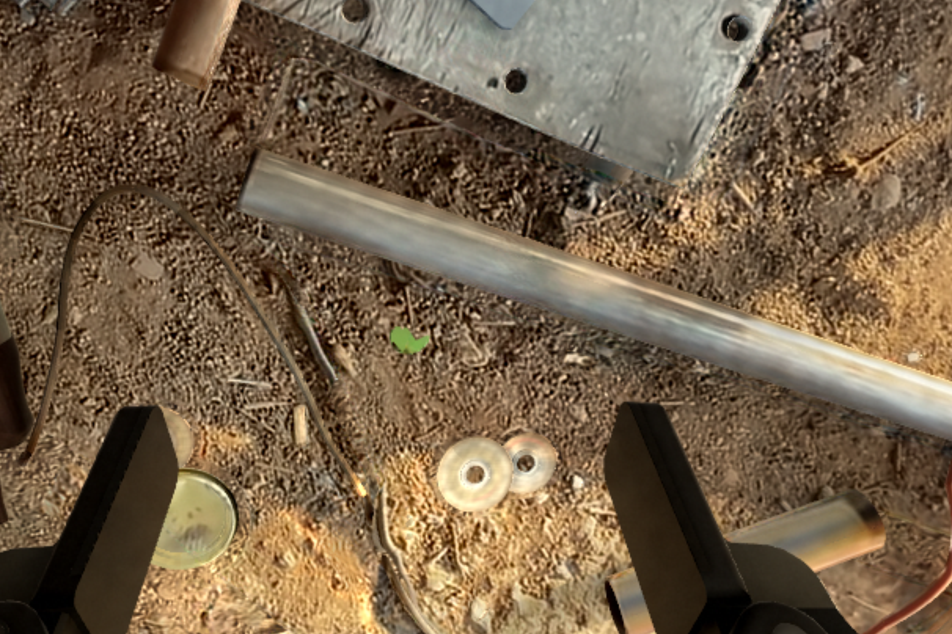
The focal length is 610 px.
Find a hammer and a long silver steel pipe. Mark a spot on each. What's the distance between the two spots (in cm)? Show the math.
Hammer: at (206, 22), depth ≈ 34.1 cm
Long silver steel pipe: at (506, 264), depth ≈ 42.3 cm
Difference in the image plane ≈ 22.5 cm
Depth difference = 42.3 − 34.1 = 8.2 cm
Distance = √(difference in the image plane² + depth difference²) = √(22.5² + 8.2²) = 23.9 cm
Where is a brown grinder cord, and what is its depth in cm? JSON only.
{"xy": [307, 394], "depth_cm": 45.5}
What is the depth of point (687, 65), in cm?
38.2
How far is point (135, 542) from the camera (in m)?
0.105
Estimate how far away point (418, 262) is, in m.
0.423
